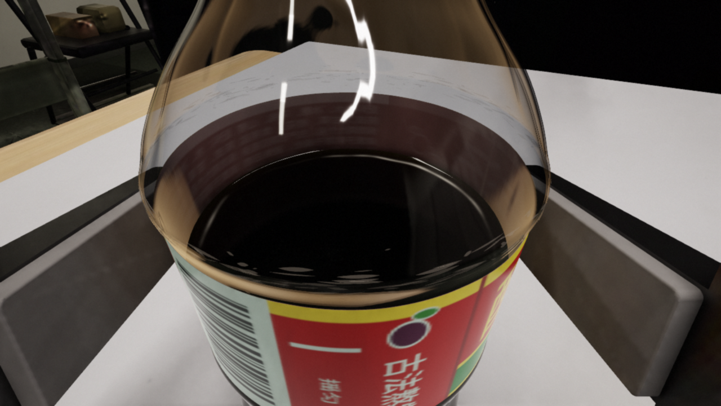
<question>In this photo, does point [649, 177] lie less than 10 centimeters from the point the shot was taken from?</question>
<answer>Nope</answer>
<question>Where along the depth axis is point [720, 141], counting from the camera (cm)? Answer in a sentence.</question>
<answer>The image puts point [720, 141] at a depth of 27.6 centimeters.</answer>
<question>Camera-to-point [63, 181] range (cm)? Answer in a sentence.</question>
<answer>The depth of point [63, 181] is 22.5 centimeters.</answer>
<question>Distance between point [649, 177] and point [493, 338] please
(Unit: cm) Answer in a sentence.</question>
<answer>A straight line from point [649, 177] to point [493, 338] would be 18.1 centimeters long.</answer>
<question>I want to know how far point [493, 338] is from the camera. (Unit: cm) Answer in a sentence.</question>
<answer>From the viewpoint of this photo, point [493, 338] is 14.2 centimeters away.</answer>
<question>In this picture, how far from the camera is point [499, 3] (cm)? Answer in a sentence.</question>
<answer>Looking through the camera, point [499, 3] is about 107.3 centimeters away.</answer>
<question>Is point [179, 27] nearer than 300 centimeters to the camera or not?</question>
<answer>Yep</answer>
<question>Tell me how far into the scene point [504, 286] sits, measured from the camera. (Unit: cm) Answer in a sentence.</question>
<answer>The camera's distance to point [504, 286] comes out to 5.1 centimeters.</answer>
